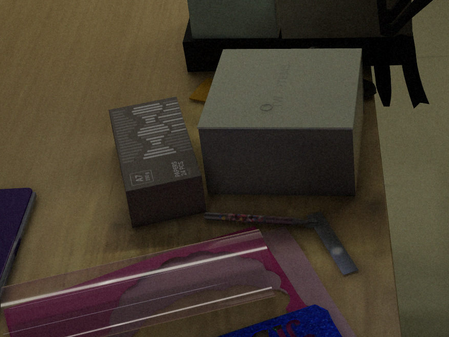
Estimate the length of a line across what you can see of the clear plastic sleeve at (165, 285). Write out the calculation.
Physical size ~ 28.5 cm
Edges: (1, 323), (272, 262)
Apparent size = sqrt((272 - 1)**2 + (323 - 262)**2) = 278 px
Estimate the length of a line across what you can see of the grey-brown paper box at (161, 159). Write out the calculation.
Physical size ~ 9.3 cm
Edges: (120, 169), (194, 153)
Apparent size = sqrt((194 - 120)**2 + (169 - 153)**2) = 76 px
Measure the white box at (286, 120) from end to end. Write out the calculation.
Physical size ~ 21.1 cm
Edges: (199, 119), (362, 122)
Apparent size = sqrt((362 - 199)**2 + (122 - 119)**2) = 163 px
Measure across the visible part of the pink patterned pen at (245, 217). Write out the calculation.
Physical size ~ 14.1 cm
Edges: (203, 215), (318, 223)
Apparent size = sqrt((318 - 203)**2 + (223 - 215)**2) = 115 px
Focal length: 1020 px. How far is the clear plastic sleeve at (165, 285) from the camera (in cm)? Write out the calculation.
Depth = focal length * physical size / apparent size = 1020 * 28.5 / 278 = 104.6 cm
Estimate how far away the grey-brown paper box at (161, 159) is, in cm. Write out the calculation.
Depth = focal length * physical size / apparent size = 1020 * 9.3 / 76 = 124.8 cm
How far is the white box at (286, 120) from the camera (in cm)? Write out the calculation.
Depth = focal length * physical size / apparent size = 1020 * 21.1 / 163 = 132.0 cm
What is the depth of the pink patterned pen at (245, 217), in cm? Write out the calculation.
Depth = focal length * physical size / apparent size = 1020 * 14.1 / 115 = 125.1 cm
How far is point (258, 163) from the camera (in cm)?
125.8
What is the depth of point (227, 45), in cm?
151.8
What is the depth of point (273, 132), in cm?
123.1
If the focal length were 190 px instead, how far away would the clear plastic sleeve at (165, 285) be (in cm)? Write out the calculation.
Depth = focal length * physical size / apparent size = 190 * 28.5 / 278 = 19.5 cm
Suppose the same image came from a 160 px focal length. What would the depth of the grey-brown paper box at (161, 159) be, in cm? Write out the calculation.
Depth = focal length * physical size / apparent size = 160 * 9.3 / 76 = 19.6 cm
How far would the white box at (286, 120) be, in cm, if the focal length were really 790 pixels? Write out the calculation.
Depth = focal length * physical size / apparent size = 790 * 21.1 / 163 = 102.3 cm
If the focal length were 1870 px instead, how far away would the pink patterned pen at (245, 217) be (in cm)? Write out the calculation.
Depth = focal length * physical size / apparent size = 1870 * 14.1 / 115 = 229.3 cm
